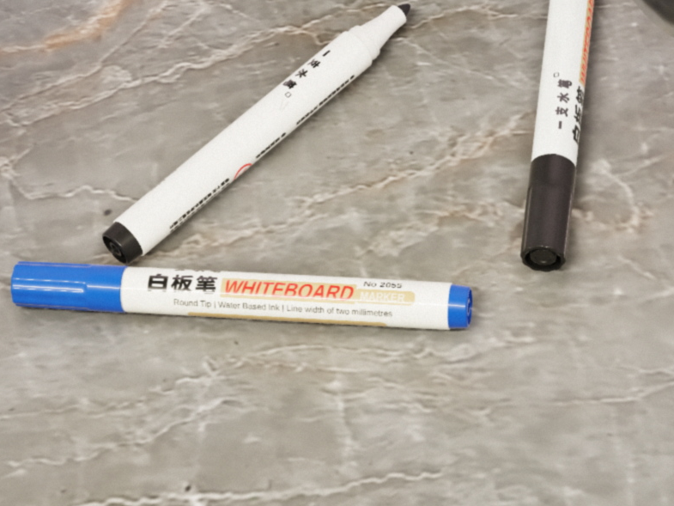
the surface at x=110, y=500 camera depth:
30 inches.
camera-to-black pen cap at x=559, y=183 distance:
31 inches.
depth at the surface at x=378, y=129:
32 inches.
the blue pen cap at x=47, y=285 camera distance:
31 inches.
